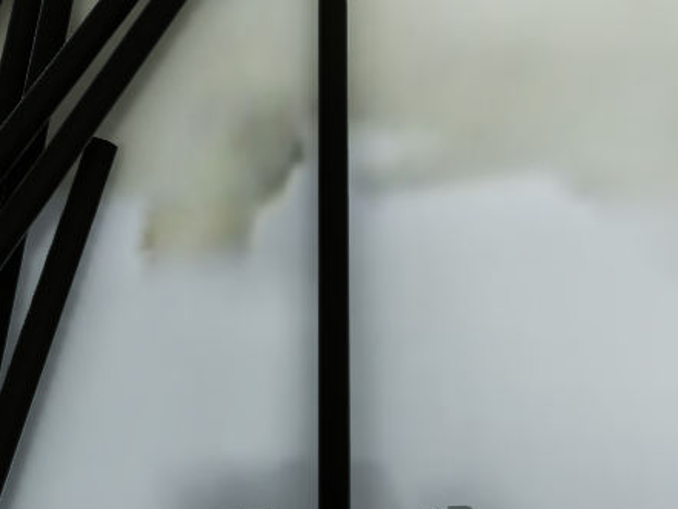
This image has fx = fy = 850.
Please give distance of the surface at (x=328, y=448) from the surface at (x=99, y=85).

Close to 0.057m.

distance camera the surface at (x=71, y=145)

It's 0.113m away.

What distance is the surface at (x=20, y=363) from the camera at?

It's about 0.109m away.

